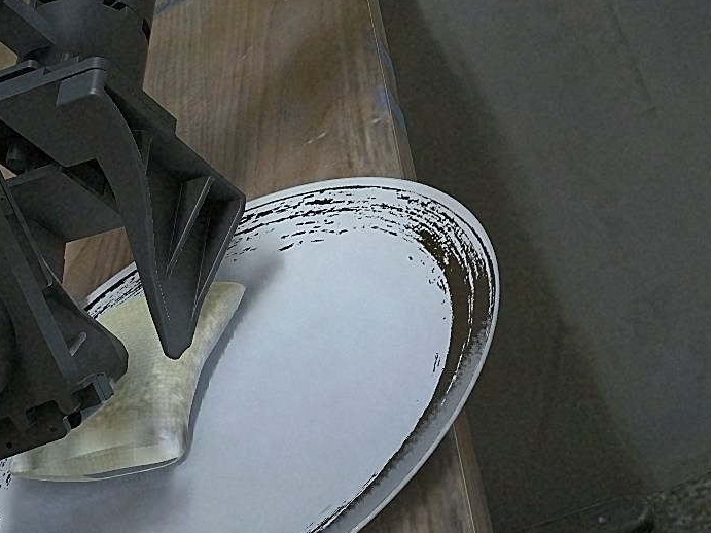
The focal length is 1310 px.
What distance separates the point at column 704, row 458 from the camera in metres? 1.54
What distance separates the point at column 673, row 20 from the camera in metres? 1.25
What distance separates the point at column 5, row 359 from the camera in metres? 0.45
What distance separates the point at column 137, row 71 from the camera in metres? 0.58
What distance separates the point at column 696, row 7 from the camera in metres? 1.24
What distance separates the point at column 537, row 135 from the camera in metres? 1.31
